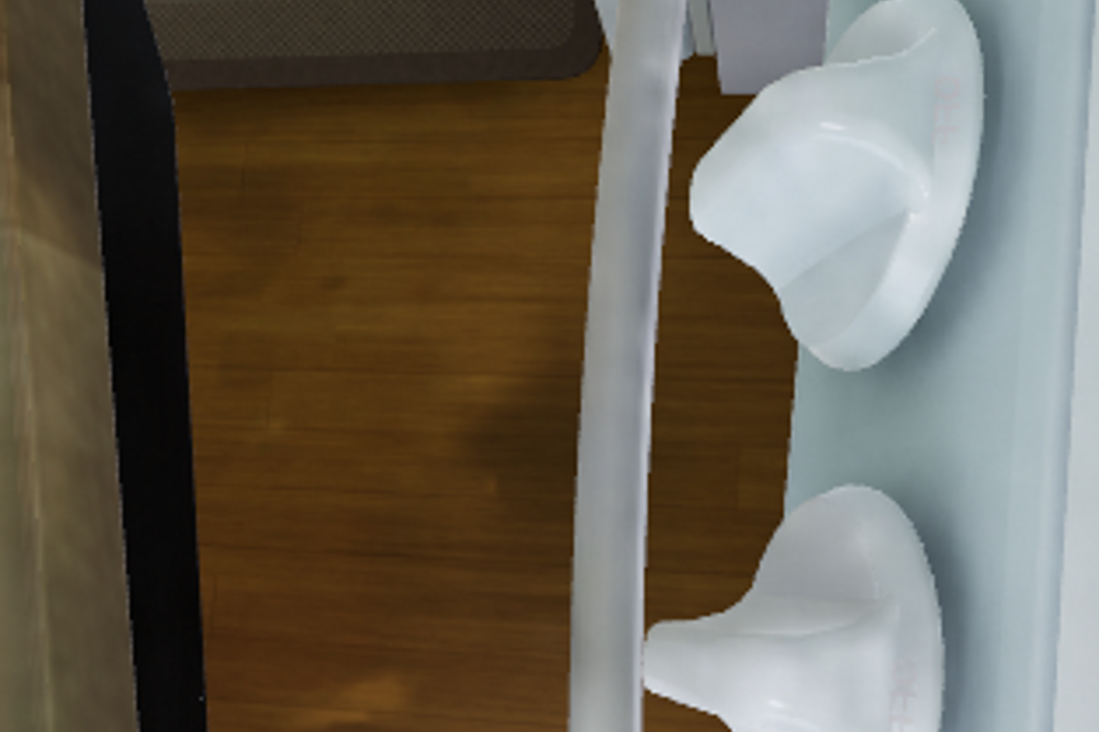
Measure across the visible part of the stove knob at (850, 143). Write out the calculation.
True span ~ 3.0 cm
Endpoints: (784, 77), (954, 248)
Span in the image = sqrt((954 - 784)**2 + (248 - 77)**2) = 241 px
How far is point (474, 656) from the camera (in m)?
1.049
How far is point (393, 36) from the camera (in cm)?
114.2
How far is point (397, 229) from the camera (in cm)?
112.1
